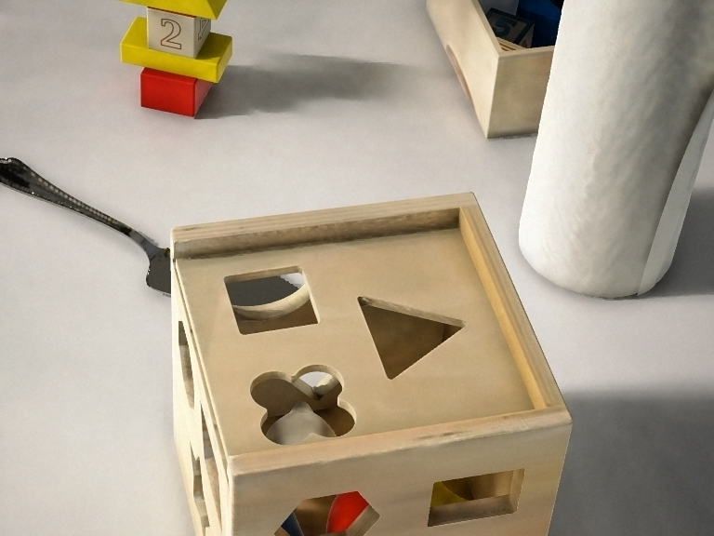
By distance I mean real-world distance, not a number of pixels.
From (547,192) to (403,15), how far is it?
0.246 meters

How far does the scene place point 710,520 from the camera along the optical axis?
838 millimetres

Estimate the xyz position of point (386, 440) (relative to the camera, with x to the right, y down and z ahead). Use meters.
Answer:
(0.011, 0.068, 0.677)

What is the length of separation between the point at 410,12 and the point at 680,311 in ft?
0.969

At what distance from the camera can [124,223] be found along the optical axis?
949 mm

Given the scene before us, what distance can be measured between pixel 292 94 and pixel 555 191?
0.214 meters

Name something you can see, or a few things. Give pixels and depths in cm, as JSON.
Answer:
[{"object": "letter block", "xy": [171, 24], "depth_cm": 98.8}, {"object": "yellow rectangular wooden block", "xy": [214, 43], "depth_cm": 101.3}, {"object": "metal cake server", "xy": [23, 179], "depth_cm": 97.5}]

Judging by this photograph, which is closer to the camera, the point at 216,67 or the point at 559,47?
the point at 559,47

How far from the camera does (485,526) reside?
2.382 feet

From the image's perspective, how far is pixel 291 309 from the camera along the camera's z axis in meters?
0.798

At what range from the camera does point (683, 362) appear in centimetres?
91.1

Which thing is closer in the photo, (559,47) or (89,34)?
(559,47)

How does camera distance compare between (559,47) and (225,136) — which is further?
(225,136)

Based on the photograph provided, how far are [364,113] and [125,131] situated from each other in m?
0.144

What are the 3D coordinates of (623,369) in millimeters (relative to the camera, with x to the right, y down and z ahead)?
(140, 53, 905)

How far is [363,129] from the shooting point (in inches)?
40.55

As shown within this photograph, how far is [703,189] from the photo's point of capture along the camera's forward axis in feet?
3.315

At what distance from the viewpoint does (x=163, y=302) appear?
0.919 m
